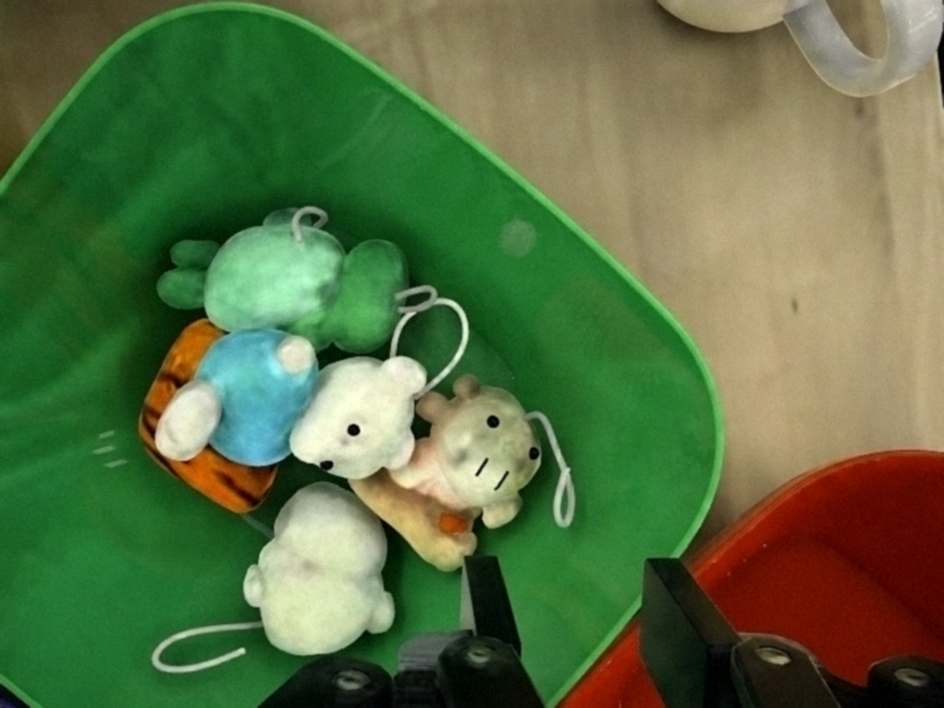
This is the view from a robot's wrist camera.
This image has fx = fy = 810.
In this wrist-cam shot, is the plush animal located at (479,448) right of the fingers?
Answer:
no
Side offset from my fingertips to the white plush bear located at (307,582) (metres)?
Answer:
left 0.066m
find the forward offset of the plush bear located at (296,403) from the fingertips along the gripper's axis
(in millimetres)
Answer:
72mm
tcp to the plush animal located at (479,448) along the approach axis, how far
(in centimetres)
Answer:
8.0cm
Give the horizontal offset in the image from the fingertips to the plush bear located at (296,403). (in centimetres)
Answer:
left 6.5cm
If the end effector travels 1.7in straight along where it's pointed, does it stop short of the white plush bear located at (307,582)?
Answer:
yes
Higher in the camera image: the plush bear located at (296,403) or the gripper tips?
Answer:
the plush bear located at (296,403)
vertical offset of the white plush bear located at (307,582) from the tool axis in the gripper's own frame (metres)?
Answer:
down 0.034m
